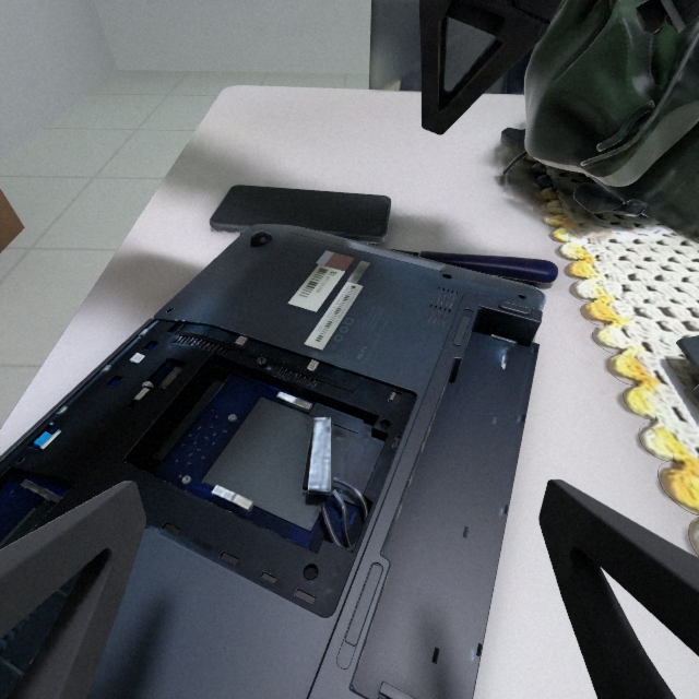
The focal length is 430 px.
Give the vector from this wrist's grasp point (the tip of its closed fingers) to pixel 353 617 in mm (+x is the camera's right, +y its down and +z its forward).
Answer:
(3, 62, 53)

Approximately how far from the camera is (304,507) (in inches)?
7.81

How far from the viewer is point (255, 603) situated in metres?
0.16

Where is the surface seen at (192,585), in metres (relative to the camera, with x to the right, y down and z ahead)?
(-0.061, 0.092, 0.166)

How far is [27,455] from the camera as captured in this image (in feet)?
0.71

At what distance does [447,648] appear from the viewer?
0.17 meters

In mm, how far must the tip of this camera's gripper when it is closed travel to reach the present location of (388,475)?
96

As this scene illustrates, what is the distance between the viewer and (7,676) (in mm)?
149

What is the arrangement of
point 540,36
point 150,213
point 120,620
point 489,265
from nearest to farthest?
point 120,620 < point 540,36 < point 489,265 < point 150,213

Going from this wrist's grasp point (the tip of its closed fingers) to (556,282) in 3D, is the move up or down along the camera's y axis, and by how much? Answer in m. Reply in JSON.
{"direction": "up", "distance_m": 0.092}

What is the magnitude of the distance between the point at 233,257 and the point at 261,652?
0.26 m

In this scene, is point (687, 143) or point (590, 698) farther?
point (687, 143)

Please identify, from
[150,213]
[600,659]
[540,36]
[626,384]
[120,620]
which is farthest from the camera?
[150,213]

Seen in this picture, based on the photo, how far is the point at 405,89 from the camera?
2.251 ft

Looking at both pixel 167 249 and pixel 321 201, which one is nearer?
pixel 167 249

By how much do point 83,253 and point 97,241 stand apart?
0.281ft

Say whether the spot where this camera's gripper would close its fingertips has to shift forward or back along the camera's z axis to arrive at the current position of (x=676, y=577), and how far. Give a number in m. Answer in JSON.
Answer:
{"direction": "back", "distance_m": 0.042}

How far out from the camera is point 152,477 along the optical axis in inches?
7.81

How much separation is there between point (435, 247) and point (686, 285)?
20.1cm

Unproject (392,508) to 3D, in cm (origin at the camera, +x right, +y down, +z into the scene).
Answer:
(1.9, 6.9, 18.5)

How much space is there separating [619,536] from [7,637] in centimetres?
20.5

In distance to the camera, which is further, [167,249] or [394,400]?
[167,249]

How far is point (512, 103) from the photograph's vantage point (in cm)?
62.9

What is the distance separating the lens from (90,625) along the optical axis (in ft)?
0.28

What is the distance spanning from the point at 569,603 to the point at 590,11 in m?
0.44

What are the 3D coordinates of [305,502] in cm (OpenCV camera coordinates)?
(-2.1, 7.2, 20.0)

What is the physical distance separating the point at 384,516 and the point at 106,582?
11.7 centimetres
